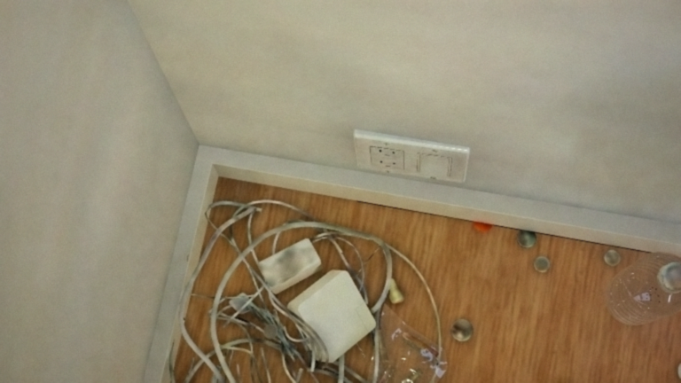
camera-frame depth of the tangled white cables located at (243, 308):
4.4 feet
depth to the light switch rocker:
4.1 feet
